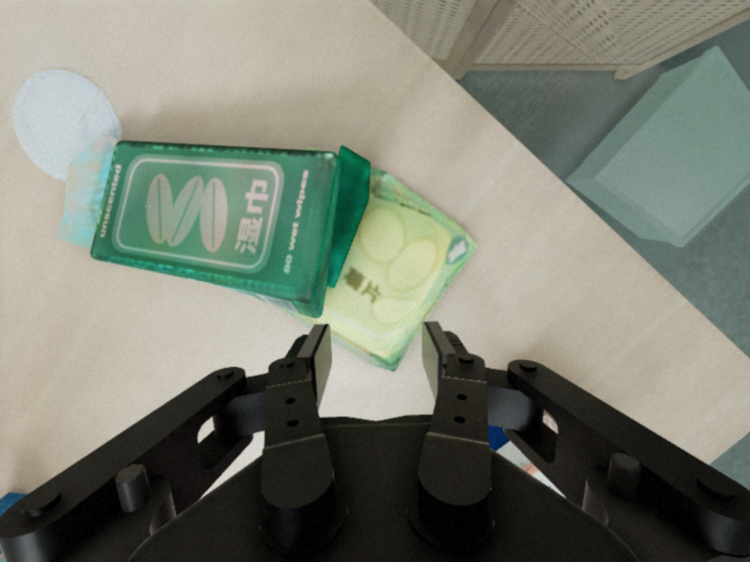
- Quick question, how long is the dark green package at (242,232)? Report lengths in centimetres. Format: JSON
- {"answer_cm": 19.3}
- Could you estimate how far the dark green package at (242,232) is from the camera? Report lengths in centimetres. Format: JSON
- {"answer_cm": 19.6}
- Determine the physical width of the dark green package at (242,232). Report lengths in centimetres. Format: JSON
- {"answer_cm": 8.5}
